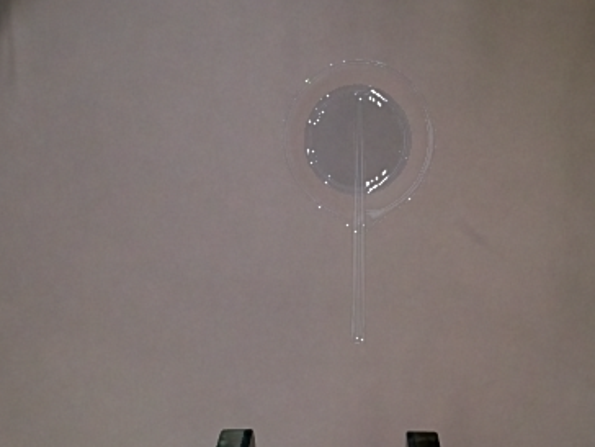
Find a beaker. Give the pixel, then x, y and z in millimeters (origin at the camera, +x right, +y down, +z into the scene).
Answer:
(326,108), at (14, -50, 250)

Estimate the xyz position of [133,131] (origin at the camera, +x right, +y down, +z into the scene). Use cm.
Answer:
(-8.0, -4.4, 29.0)

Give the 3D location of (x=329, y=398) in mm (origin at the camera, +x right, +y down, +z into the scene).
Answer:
(18, 98, 301)

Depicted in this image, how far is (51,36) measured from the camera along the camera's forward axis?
287 mm

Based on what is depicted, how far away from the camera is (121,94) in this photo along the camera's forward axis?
0.288m

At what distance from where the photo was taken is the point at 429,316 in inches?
11.36

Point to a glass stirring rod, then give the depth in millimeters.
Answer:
(358, 195), 219 millimeters

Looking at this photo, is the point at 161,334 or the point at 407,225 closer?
the point at 407,225

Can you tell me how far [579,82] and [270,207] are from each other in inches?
6.46

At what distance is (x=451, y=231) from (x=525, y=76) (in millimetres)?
83

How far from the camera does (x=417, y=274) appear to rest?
0.286 m

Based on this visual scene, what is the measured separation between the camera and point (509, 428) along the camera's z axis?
0.961ft

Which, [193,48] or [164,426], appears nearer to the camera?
[193,48]

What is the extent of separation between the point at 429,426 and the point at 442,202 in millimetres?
127

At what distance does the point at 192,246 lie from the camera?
29.5 centimetres

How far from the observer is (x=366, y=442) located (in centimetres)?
30.2

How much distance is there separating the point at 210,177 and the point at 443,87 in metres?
0.124

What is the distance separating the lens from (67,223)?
0.300 meters
